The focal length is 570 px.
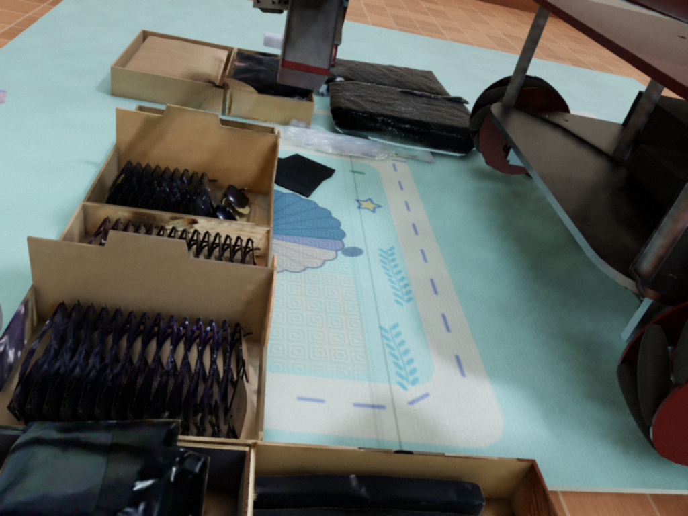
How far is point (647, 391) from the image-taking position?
53.5 cm

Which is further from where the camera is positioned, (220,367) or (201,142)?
(201,142)

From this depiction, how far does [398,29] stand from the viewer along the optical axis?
203.7 cm

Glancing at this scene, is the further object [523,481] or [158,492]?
[523,481]

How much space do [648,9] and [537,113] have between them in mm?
688

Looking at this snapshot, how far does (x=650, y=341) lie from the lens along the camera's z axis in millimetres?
543

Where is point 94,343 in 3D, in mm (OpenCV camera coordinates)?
(-237, 81, 541)

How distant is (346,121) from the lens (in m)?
1.12

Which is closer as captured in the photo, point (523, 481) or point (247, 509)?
point (247, 509)

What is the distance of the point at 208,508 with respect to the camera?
18.28 inches

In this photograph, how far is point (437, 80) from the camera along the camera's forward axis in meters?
1.45

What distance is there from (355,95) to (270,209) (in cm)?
51.9

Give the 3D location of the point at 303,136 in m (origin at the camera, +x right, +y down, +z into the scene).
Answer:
(-0.076, -0.227, 1.067)

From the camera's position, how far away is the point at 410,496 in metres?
0.47

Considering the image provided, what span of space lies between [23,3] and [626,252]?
1.48 meters

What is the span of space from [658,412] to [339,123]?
782mm

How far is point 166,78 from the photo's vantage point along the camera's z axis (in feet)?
3.41
